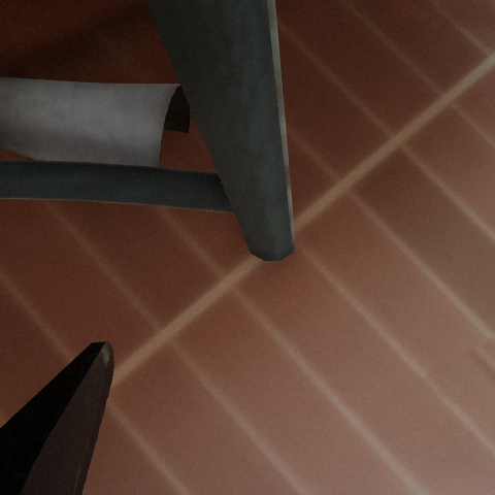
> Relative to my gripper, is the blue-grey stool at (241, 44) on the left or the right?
I'm going with left.
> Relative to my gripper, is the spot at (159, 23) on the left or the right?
I'm going with left.
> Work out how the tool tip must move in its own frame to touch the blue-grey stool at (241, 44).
You'd move 3.2 cm left, 1.9 cm up and 11.7 cm forward.
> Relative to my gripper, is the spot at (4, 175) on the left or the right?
I'm going with left.
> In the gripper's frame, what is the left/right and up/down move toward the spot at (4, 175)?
To line the gripper up with the spot at (4, 175) in its own frame, it should move 14.7 cm left and 5.8 cm down.
